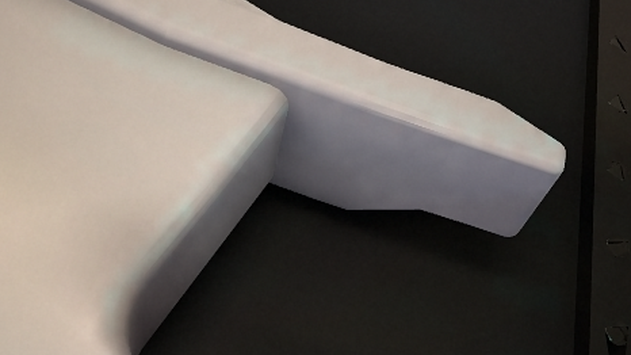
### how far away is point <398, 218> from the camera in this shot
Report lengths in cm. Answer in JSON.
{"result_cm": 21.7}

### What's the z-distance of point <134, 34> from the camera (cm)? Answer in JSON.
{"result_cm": 18.4}

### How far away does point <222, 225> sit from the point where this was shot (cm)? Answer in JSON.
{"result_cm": 18.8}

